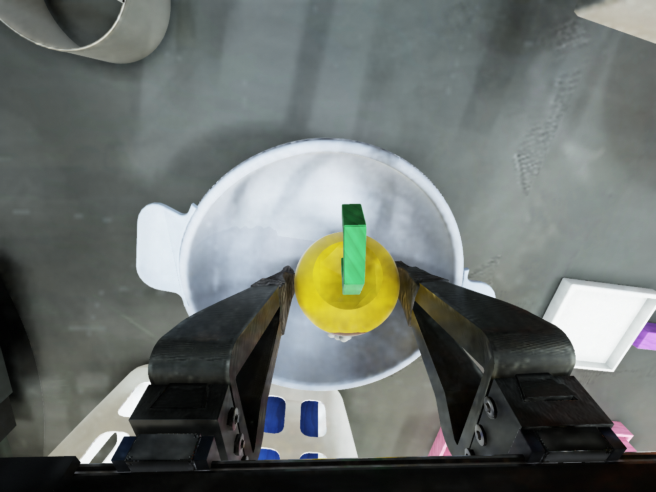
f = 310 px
**How long would a straight line from the metal cutter at x=134, y=44 to the yellow apple at x=335, y=282 be?**
roughly 5.0 in

**The yellow apple at x=335, y=282 — depth?**
roughly 5.0 in

**Tell me how far it is between the spot at x=525, y=183 and the spot at x=92, y=70.**
roughly 8.9 in

**The metal cutter at x=134, y=44: less than 3 in from camera?**
no

**What distance separates the spot at x=503, y=126 from the camera?**
roughly 6.3 in

**Between the spot at x=92, y=70 and the spot at x=525, y=183, which is at greater depth?**
the spot at x=525, y=183

**Tell me if the spot at x=625, y=286 is nearer to the camera than 3.4 in.**
no

